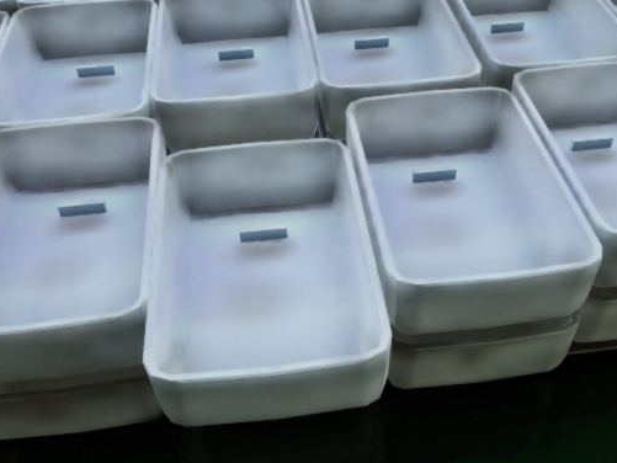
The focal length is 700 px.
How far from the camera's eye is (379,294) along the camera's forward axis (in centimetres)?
11.6

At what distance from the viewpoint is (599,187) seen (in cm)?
15.8

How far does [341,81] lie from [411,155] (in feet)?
0.128

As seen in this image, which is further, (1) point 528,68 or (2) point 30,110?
(2) point 30,110

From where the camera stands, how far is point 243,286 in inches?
5.55

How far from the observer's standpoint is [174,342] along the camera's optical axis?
0.126 metres

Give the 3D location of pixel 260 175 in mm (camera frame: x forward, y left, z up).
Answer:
(153, 10, 12)

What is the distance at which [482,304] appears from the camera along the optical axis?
0.122 m

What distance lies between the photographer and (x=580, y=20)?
201 mm

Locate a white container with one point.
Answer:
[472,205]

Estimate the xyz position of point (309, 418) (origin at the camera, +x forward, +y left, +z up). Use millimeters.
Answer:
(147, 0, -39)

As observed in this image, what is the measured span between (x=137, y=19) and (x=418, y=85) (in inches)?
3.46

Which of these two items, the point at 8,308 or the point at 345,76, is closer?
the point at 8,308

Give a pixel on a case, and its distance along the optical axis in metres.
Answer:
(241, 308), 0.137 metres

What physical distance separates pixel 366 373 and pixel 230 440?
4.7cm

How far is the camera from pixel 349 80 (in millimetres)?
196

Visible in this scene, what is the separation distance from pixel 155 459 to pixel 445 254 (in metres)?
0.072

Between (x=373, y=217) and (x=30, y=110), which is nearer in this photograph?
(x=373, y=217)

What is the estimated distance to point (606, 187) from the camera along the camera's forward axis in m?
0.158
